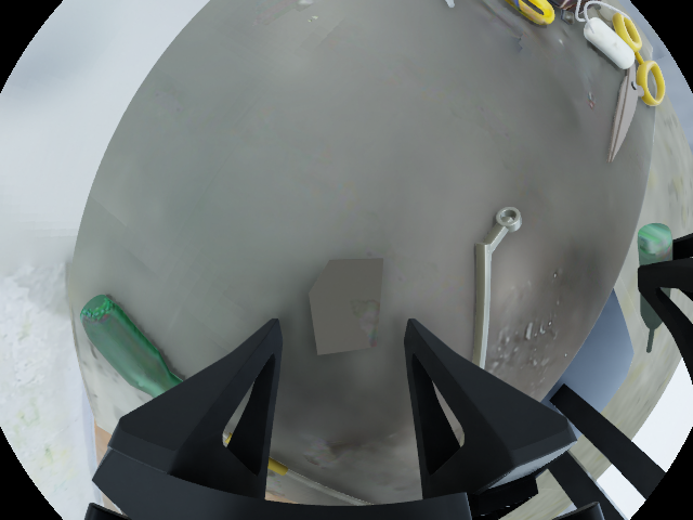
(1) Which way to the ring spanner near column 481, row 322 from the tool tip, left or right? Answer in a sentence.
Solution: The lateral correction needed for the ring spanner near column 481, row 322 is to the right.
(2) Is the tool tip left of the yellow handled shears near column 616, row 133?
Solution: yes
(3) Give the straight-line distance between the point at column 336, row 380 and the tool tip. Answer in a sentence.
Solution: The distance separating the point at column 336, row 380 from the fingertips is 2.0 in.
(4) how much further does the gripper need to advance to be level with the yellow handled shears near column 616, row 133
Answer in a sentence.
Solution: Measured along the approach axis, the fingertips are short of the yellow handled shears near column 616, row 133 by 2.6 in.
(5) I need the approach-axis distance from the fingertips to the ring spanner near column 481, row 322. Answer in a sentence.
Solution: The forward offset of the ring spanner near column 481, row 322 from the gripper's fingertips along the gripper's pointing direction is 0.5 in.
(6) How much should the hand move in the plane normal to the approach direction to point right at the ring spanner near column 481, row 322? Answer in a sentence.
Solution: The alignment correction needed for the ring spanner near column 481, row 322 in the gripper's frame is 2.9 in right and 0.5 in down.
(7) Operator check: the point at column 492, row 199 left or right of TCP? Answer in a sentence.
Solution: Measured against the claw, the point at column 492, row 199 lies right.
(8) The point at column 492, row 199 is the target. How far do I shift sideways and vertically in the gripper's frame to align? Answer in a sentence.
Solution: In the tool frame, pointing the fingers straight at the point at column 492, row 199 calls for a shift of 3.2 in right and 1.8 in up.
